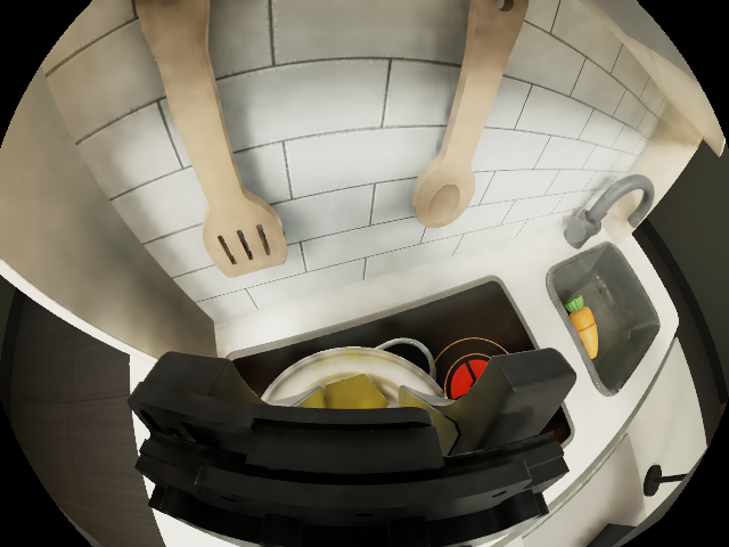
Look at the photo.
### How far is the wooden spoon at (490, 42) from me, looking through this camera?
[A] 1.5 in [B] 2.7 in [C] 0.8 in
[B] 2.7 in

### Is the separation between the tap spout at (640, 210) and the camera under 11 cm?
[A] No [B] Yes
[A] No

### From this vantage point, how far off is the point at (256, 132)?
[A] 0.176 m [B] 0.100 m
[B] 0.100 m

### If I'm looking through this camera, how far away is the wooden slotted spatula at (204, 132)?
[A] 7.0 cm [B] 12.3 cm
[A] 7.0 cm

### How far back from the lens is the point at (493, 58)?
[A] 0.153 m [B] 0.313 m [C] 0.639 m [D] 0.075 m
[D] 0.075 m

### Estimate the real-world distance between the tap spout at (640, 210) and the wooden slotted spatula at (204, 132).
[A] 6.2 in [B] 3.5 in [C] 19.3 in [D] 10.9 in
[C] 19.3 in

